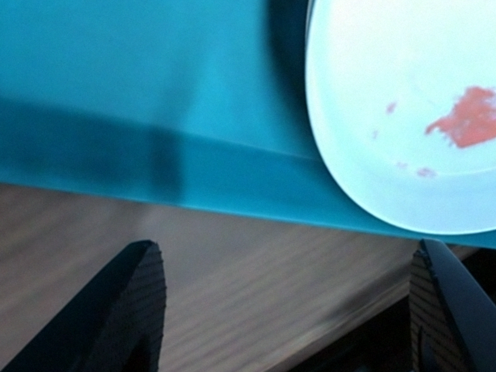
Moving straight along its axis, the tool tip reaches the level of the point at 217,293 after 9 centimeters.
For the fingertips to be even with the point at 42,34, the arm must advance 7 centimeters.
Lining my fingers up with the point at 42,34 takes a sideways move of 6 centimeters left.
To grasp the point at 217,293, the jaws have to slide left.
